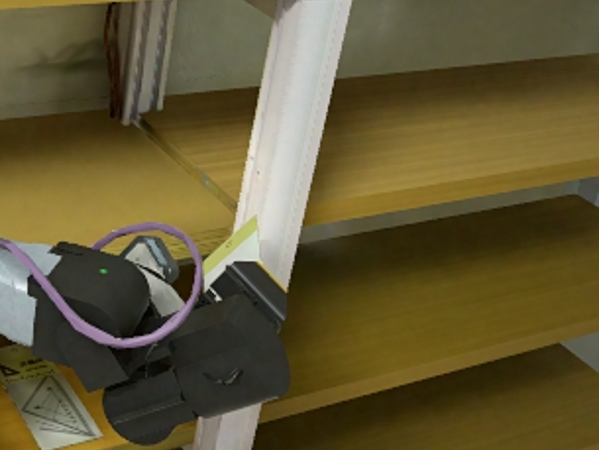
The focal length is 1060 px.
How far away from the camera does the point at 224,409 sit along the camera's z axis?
72.5 cm

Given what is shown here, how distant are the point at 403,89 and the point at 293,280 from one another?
0.31 metres

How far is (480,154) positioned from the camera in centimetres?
136.2

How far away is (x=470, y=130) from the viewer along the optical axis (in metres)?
1.43

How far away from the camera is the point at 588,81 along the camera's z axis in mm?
1684

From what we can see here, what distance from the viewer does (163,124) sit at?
1270 mm

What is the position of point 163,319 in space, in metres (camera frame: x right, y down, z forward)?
(-0.097, 0.068, 0.753)

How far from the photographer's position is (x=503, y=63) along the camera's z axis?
1.69 m

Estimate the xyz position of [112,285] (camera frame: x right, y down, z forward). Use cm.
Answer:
(-12.8, 4.2, 72.0)

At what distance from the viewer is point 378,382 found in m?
1.40

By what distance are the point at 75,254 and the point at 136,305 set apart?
58mm

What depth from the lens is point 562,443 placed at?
5.965 ft

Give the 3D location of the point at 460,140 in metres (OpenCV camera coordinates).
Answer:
(0.201, -0.108, 1.390)

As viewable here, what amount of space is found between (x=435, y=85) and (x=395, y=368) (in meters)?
0.42

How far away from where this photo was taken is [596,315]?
1633 millimetres
